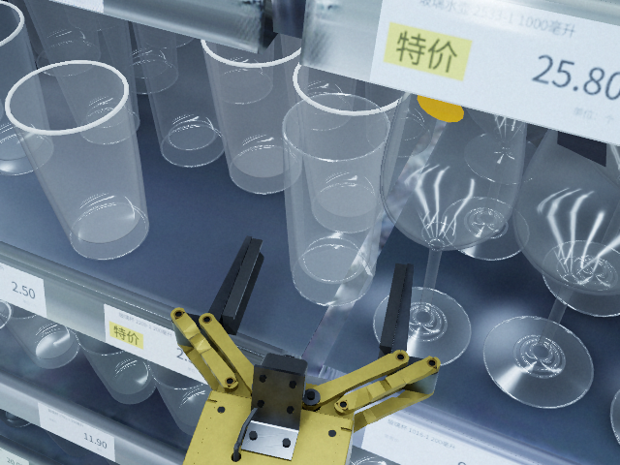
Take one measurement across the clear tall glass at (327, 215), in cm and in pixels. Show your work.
Actual size ~ 15.1 cm
Edge pixels: (320, 305), (339, 93)
Size in pixels = sqrt((339 - 320)**2 + (305 - 93)**2) = 213 px
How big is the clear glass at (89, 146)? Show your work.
Actual size ~ 14.5 cm
Edge pixels: (50, 64), (138, 246)
Size in pixels = sqrt((138 - 50)**2 + (246 - 64)**2) = 202 px
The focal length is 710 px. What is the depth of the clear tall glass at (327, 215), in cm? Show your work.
Distance = focal length * actual size / size in pixels = 710 * 15.1 / 213 = 50.3 cm
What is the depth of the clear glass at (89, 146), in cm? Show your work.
Distance = focal length * actual size / size in pixels = 710 * 14.5 / 202 = 51.0 cm
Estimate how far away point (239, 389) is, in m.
0.41
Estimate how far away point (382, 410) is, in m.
0.42
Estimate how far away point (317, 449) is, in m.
0.37
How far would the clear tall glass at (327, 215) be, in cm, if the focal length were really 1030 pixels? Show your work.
Distance = focal length * actual size / size in pixels = 1030 * 15.1 / 213 = 73.0 cm
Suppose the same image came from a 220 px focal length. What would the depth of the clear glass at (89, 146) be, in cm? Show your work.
Distance = focal length * actual size / size in pixels = 220 * 14.5 / 202 = 15.8 cm
